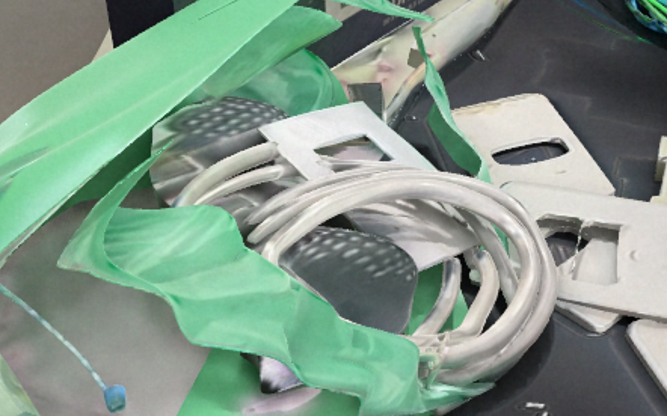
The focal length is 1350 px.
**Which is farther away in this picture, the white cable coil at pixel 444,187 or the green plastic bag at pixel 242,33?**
white cable coil

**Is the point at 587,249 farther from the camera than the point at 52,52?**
no

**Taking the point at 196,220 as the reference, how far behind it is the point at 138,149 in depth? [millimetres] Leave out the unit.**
203

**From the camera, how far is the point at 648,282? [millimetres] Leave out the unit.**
718

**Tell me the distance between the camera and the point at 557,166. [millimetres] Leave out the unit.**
803

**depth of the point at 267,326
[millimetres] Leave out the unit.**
568

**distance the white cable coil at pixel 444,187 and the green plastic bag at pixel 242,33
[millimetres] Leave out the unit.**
152

